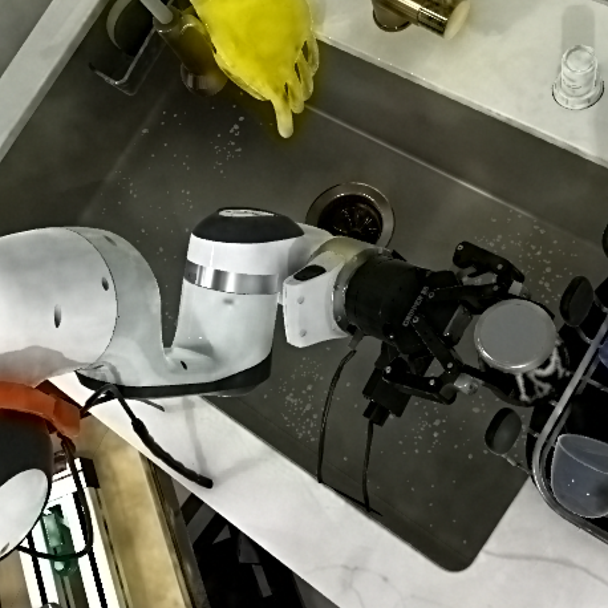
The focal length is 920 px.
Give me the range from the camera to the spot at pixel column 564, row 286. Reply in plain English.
Relative to the camera, the spot at pixel column 564, row 286 sits at a depth of 114.2 cm.

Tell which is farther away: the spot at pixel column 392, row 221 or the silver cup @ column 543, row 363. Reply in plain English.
Of the spot at pixel column 392, row 221 and the silver cup @ column 543, row 363, the camera is farther from the spot at pixel column 392, row 221.

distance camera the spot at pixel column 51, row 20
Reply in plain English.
From the lens, the spot at pixel column 51, row 20 is about 113.2 cm away.

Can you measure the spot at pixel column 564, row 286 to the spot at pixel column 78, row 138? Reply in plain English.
Measured point to point, the spot at pixel column 564, row 286 and the spot at pixel column 78, row 138 are 64.6 cm apart.

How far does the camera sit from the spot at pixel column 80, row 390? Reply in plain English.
From the lens, the spot at pixel column 80, row 390 is about 99.7 cm away.

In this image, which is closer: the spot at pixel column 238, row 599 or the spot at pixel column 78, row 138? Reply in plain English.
Of the spot at pixel column 238, row 599 and the spot at pixel column 78, row 138, the camera is closer to the spot at pixel column 78, row 138.

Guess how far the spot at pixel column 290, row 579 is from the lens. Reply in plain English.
Along the camera's viewing axis, the spot at pixel column 290, row 579 is 171.2 cm out.

